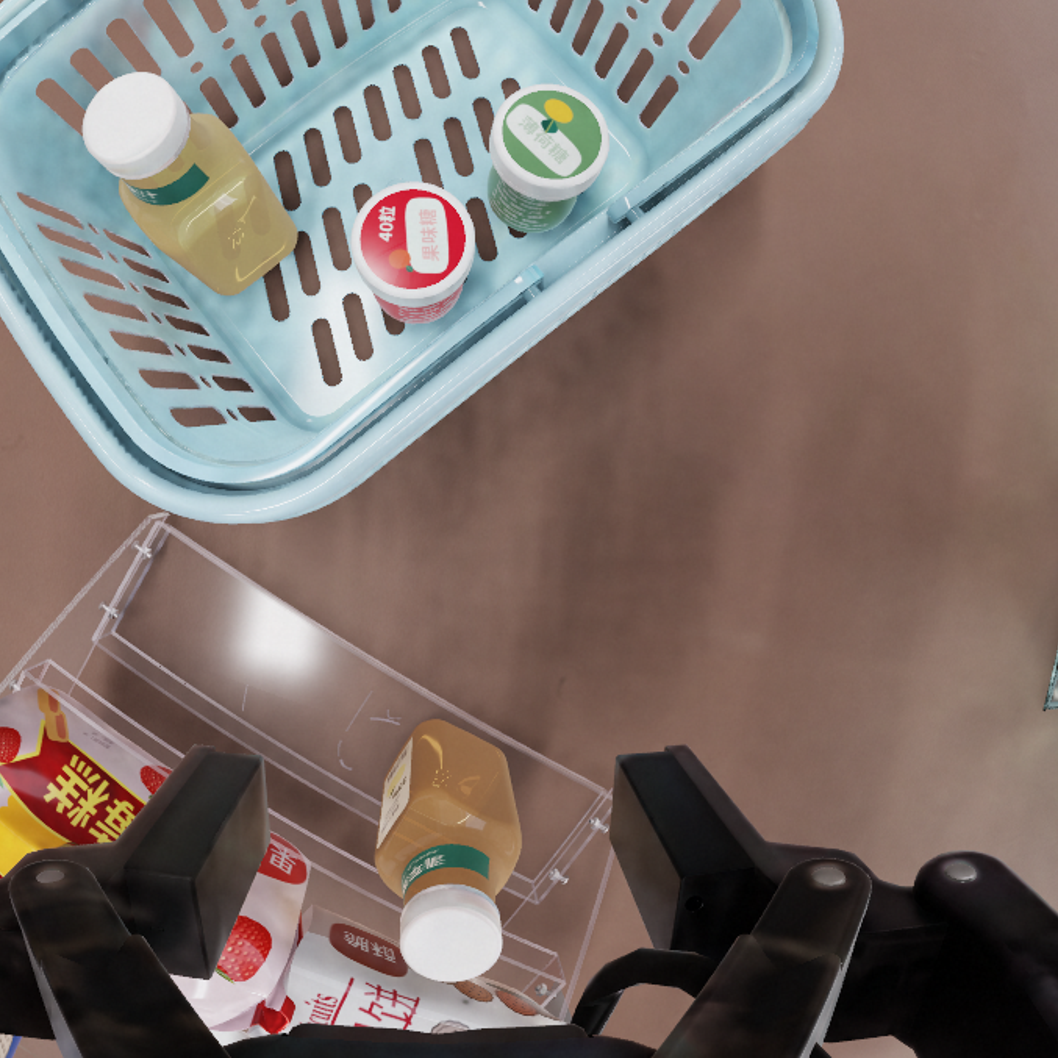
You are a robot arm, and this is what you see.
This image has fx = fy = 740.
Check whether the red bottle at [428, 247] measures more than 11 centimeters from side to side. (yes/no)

no

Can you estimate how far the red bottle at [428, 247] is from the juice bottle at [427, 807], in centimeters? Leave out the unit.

24.4

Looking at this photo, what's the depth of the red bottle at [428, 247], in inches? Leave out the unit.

12.3

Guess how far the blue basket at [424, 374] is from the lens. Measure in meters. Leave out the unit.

0.235

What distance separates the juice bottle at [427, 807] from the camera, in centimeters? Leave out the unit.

29.9

